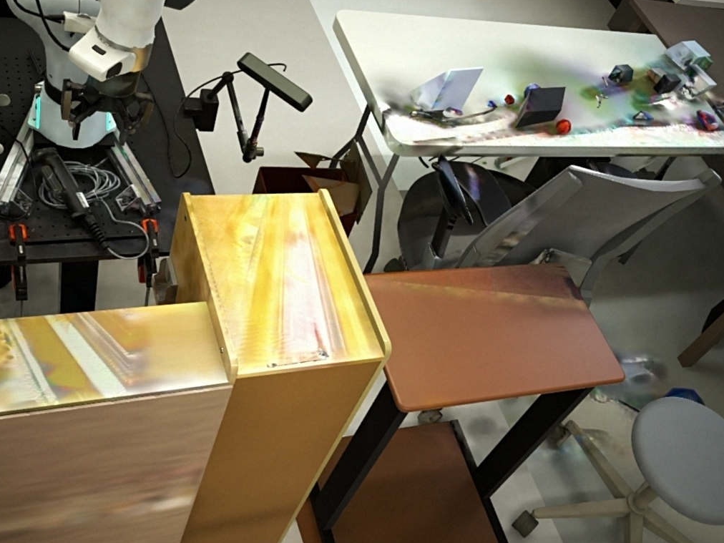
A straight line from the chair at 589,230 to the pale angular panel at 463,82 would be 0.55 m long.
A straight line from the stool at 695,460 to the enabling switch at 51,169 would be 1.76 m long.
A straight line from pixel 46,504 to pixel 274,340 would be 0.50 m long.
